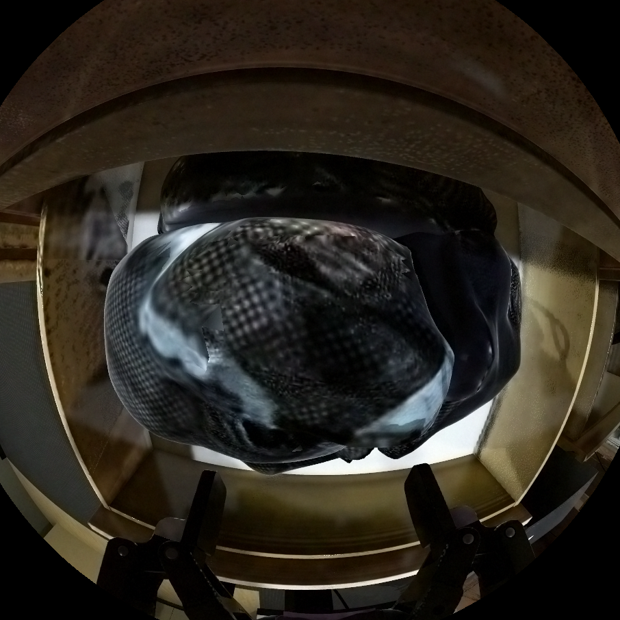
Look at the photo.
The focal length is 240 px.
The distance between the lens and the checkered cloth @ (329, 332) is 4.5in.
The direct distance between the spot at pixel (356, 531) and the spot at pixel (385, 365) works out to 10.7in.
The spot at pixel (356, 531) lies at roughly 8.4in from the camera.
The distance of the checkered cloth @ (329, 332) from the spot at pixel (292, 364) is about 0.9in.
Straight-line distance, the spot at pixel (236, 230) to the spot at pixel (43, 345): 8.7in.
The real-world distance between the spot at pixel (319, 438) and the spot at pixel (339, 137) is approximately 6.4in.
